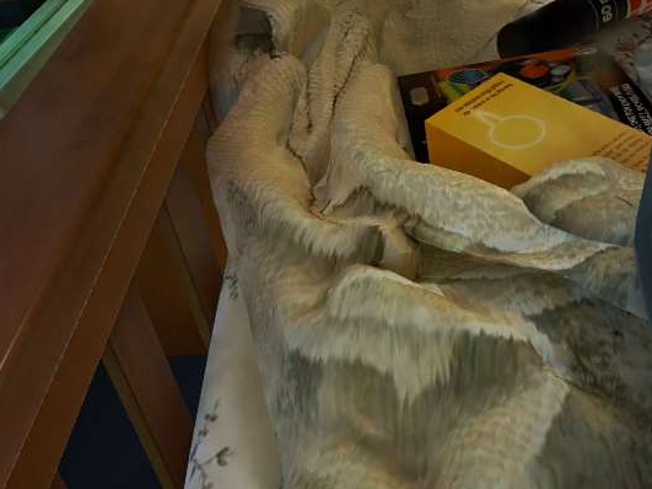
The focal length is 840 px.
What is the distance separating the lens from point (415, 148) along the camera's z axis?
1.422ft

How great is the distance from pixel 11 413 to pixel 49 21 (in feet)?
1.374

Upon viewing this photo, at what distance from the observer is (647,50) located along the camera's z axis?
0.460 metres

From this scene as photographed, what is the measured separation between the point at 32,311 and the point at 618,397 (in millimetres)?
177

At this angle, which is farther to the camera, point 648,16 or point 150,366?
point 648,16

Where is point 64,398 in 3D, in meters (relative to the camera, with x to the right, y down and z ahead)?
(-0.088, 0.052, 0.280)

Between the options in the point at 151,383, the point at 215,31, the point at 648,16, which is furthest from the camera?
the point at 648,16

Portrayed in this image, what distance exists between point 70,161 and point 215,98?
0.210m

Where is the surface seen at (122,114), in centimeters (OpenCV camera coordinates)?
(-7.8, -4.9, 31.9)

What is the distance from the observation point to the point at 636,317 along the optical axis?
0.268 meters

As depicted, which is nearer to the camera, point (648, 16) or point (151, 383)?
point (151, 383)

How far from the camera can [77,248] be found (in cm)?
25.8

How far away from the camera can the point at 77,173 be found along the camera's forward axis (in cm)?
28.7

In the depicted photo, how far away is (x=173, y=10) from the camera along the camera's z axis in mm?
404

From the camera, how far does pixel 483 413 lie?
26.2 cm

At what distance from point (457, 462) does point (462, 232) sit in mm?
87

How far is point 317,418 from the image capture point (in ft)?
0.984

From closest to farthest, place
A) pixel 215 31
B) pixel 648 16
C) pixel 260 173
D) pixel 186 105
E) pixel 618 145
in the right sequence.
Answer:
pixel 618 145 → pixel 260 173 → pixel 186 105 → pixel 215 31 → pixel 648 16

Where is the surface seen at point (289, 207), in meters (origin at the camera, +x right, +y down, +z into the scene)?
(-0.016, -0.016, 0.354)

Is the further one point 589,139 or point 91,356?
point 589,139

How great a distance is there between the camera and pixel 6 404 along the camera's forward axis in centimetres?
21.0

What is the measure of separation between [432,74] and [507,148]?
0.578 ft

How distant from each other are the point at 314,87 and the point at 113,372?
20.8 centimetres
